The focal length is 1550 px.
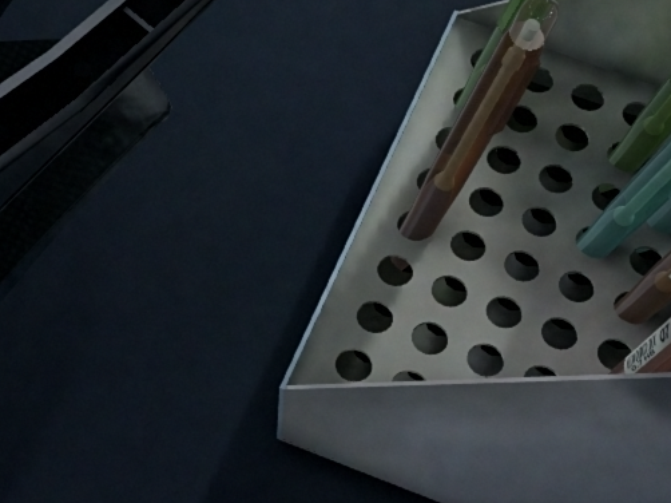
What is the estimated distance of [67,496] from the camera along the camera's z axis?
46.8 centimetres

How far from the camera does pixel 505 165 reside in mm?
524

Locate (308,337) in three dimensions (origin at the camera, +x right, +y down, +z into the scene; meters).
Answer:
(-0.008, 0.026, 0.461)

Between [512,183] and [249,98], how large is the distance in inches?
4.25

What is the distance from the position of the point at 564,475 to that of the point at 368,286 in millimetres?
86

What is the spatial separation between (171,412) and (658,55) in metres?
0.20

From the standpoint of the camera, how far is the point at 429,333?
0.49 m

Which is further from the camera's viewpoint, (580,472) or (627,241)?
(627,241)

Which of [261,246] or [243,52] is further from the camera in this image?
[243,52]

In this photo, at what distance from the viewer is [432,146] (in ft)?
1.65

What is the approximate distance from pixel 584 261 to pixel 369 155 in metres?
0.09

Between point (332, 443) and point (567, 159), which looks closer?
point (332, 443)

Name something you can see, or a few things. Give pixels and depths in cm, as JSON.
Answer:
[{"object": "brown pencil", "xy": [500, 101], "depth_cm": 42.1}]

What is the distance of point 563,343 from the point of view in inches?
19.24

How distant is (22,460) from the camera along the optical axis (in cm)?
47.3

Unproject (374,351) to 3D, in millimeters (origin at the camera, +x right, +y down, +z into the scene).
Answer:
(12, 30, 461)

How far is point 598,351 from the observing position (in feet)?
1.60

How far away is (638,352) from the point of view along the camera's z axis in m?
0.41
